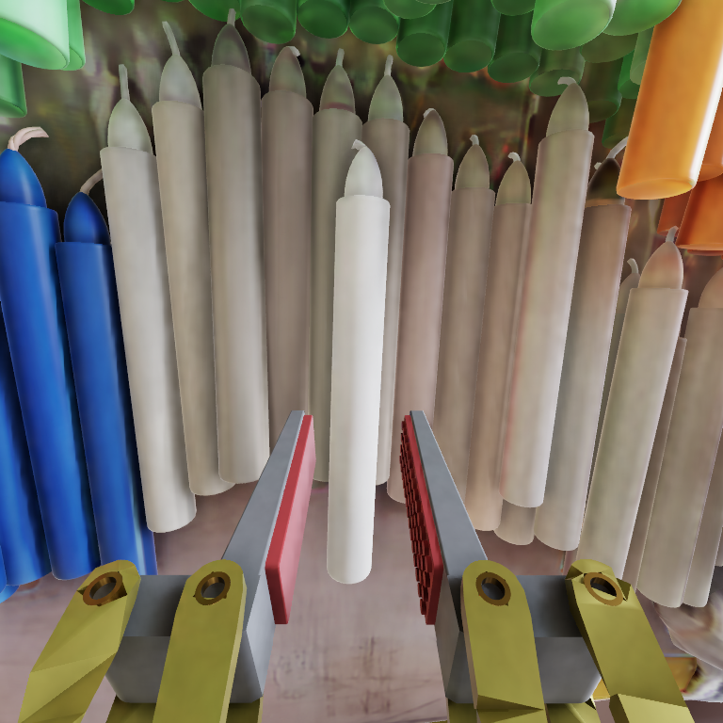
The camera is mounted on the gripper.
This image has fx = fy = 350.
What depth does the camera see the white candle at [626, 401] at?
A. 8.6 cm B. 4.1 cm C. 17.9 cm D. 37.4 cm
C

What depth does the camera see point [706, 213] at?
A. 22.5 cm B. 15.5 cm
B

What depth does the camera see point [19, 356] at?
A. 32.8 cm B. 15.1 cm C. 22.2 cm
B

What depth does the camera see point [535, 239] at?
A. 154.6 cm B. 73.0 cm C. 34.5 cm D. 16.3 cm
D

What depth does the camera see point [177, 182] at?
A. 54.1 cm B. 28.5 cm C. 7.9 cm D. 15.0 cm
D

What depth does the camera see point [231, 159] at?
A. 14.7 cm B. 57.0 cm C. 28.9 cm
A

